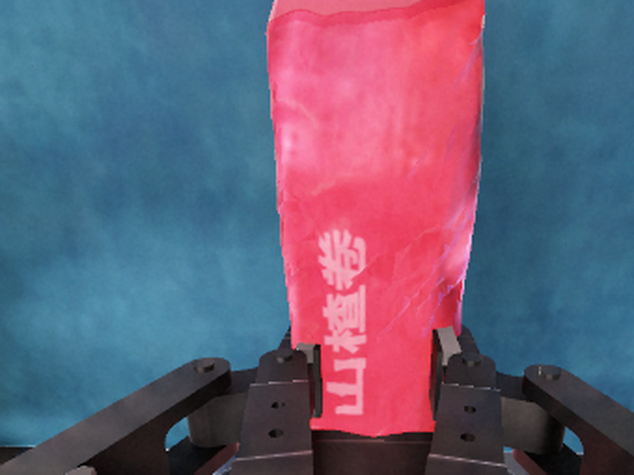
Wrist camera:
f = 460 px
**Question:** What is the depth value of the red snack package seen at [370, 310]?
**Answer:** 122 millimetres

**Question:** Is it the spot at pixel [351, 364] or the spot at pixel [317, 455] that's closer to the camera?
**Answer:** The spot at pixel [317, 455]

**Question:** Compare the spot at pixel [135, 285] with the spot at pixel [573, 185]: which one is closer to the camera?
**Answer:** The spot at pixel [573, 185]

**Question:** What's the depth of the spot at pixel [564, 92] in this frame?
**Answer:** 181 millimetres

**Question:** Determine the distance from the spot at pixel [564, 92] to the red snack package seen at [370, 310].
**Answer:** 129 millimetres

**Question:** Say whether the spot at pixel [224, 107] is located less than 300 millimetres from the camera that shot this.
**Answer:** Yep

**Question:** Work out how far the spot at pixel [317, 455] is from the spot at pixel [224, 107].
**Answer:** 159 millimetres

